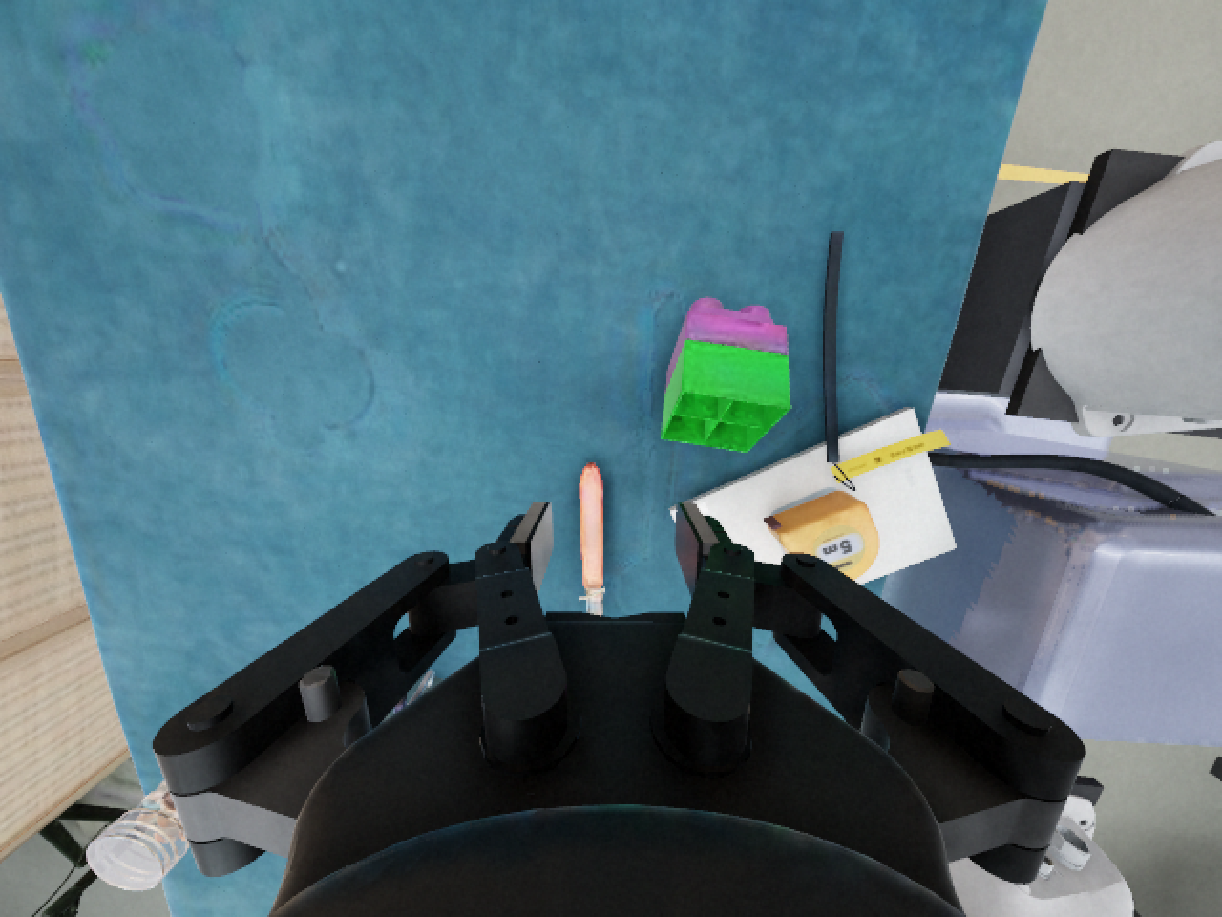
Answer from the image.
The width across the green toy block at 695,413 works out to 7.6 centimeters.
